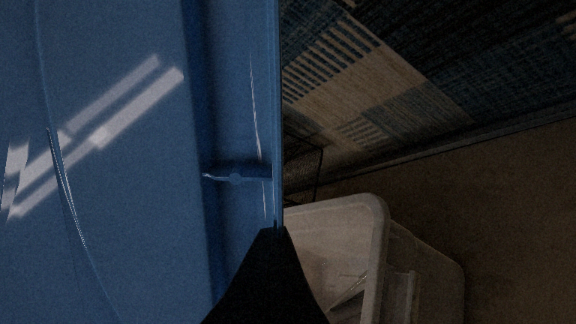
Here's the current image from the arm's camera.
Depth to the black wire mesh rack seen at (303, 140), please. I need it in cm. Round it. Its depth is about 61 cm.
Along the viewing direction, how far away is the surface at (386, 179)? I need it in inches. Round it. I'd estimate 23 in.
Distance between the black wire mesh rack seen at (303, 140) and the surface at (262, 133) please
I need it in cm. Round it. roughly 51 cm
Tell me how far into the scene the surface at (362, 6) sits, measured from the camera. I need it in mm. Looks like 374 mm.
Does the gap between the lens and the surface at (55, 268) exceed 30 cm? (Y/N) N
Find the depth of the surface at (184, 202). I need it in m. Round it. Roughly 0.10 m.
